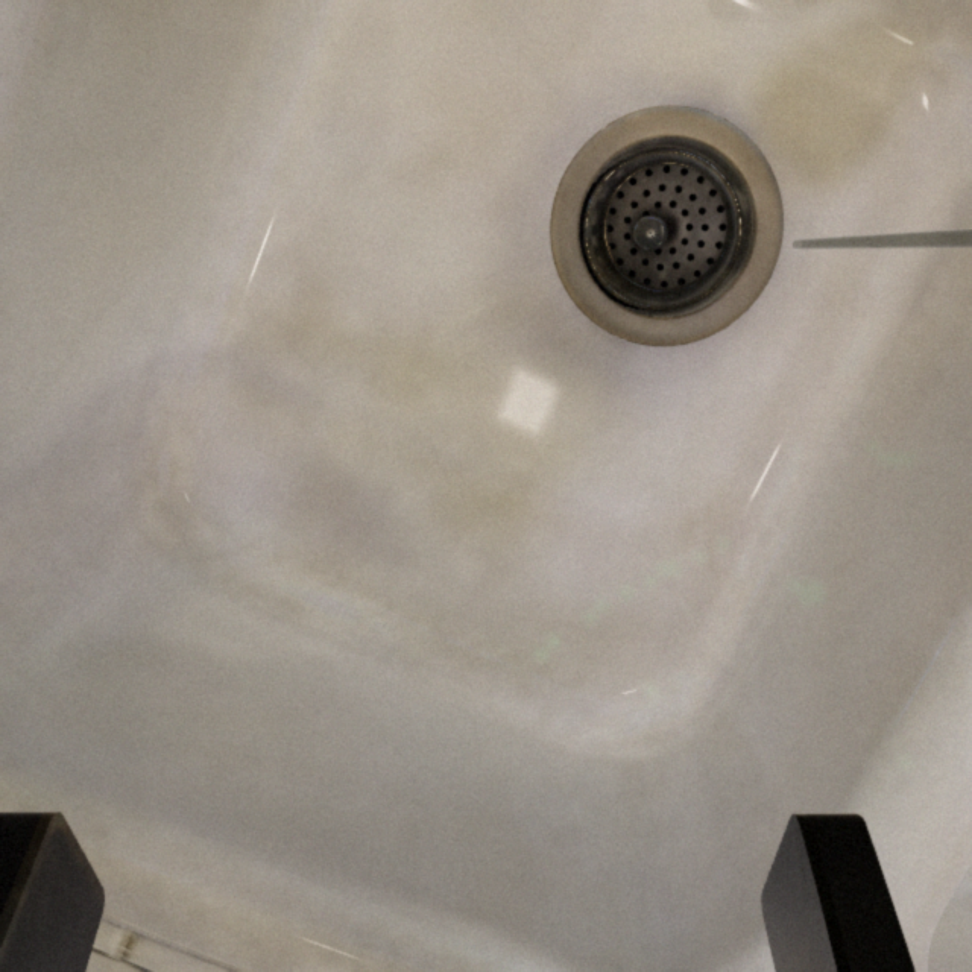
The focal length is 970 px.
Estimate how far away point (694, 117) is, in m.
0.471
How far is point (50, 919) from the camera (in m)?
0.107
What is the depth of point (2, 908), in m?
0.099
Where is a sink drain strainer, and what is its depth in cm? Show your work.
Position in the image: (661, 230)
Edges: (605, 286), (721, 170)
Apparent size = √((721 − 605)² + (286 − 170)²) = 164 px
True size ≈ 8.2 cm
Depth = focal length × true size ÷ apparent size = 970 × 8.2 ÷ 164 = 48.5 cm
